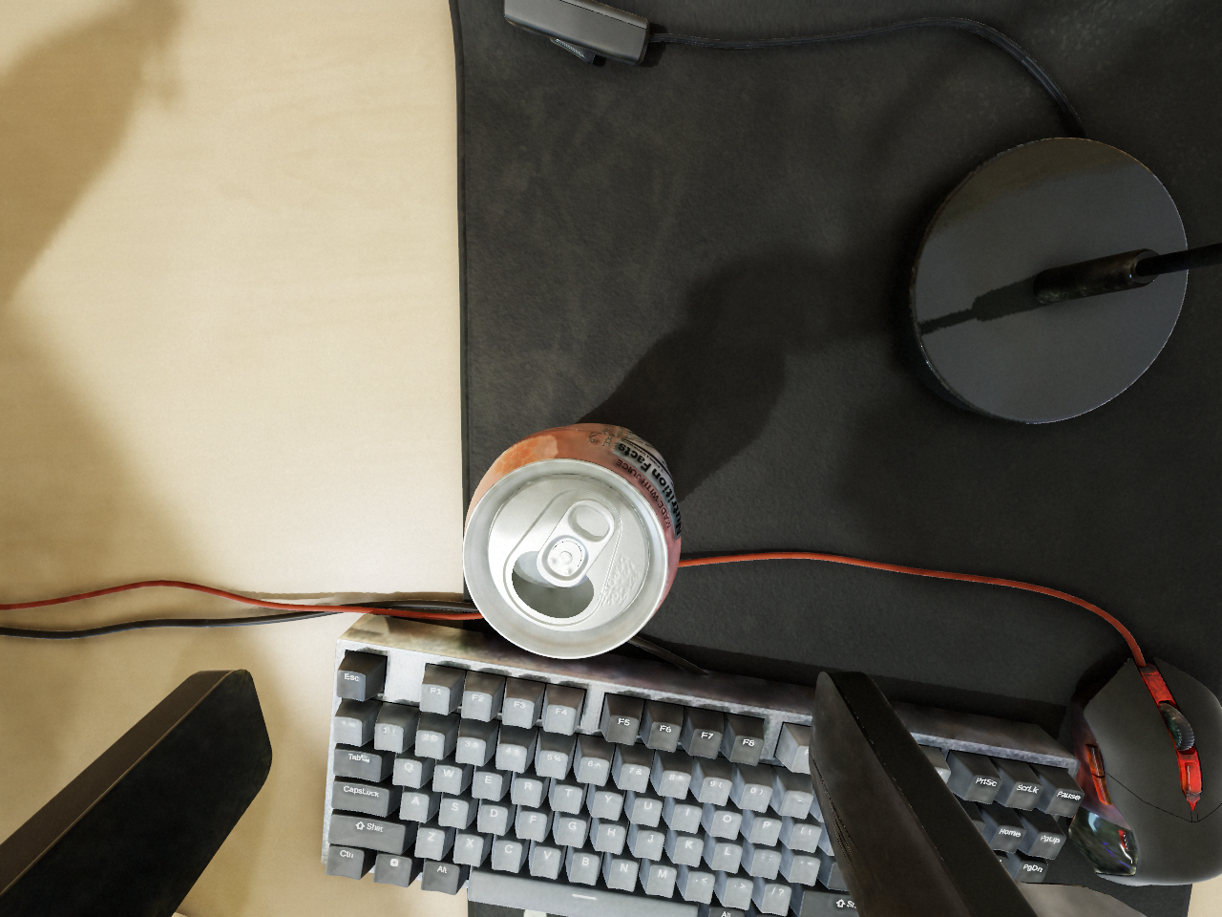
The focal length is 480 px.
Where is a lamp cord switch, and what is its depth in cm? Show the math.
Pixel: (624, 39)
Edges: (503, 3), (646, 50)
Size in pixels = √((646 - 503)² + (50 - 3)²) = 151 px
Real size ≈ 6.1 cm
Depth = focal length × real size / size in pixels = 480 × 6.1 / 151 = 19.4 cm
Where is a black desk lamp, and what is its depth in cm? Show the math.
Pixel: (1031, 255)
Edges: (950, 190), (1138, 378)
Size in pixels = √((1138 - 950)² + (378 - 190)²) = 266 px
Real size ≈ 12.1 cm
Depth = focal length × real size / size in pixels = 480 × 12.1 / 266 = 21.8 cm
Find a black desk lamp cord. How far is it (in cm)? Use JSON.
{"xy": [1076, 123], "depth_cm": 21.8}
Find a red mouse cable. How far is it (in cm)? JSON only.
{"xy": [1116, 623], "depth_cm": 24.2}
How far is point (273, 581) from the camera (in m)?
0.252
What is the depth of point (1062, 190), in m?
0.206
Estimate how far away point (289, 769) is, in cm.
26.3
